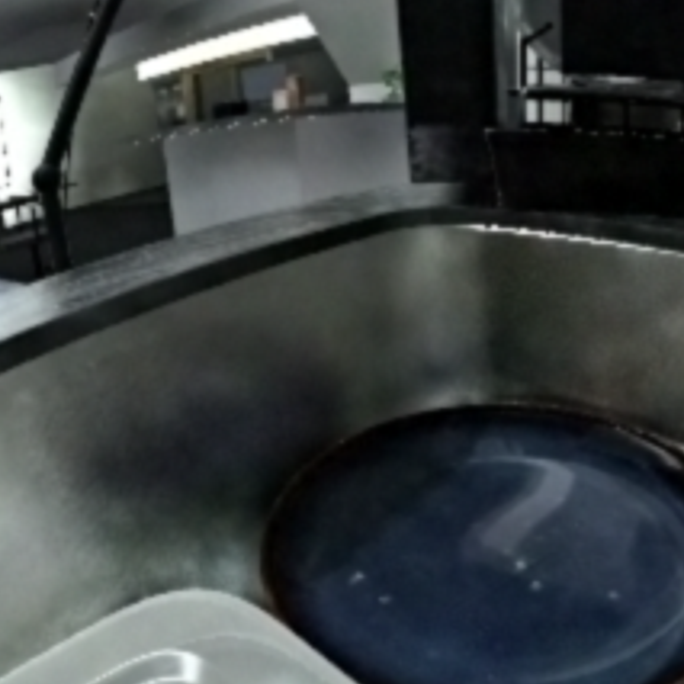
- Guess how far pixel (x=261, y=393) is from the lens.
A. 95 mm B. 52 mm C. 313 mm D. 172 mm
- C. 313 mm
- Find the depth of the dark blue plate located at (x=576, y=614).
A. 224 mm B. 440 mm
- A. 224 mm
- Which lies at the greater depth: pixel (x=579, y=637) or pixel (x=345, y=415)?
A. pixel (x=579, y=637) B. pixel (x=345, y=415)
- B. pixel (x=345, y=415)
- Identify whichever of pixel (x=300, y=570) and pixel (x=544, y=643) lies farther from the camera.
A. pixel (x=544, y=643) B. pixel (x=300, y=570)
- B. pixel (x=300, y=570)
- Which of pixel (x=470, y=592) and pixel (x=332, y=303) is at the greater distance from the camera?
A. pixel (x=470, y=592) B. pixel (x=332, y=303)
- B. pixel (x=332, y=303)
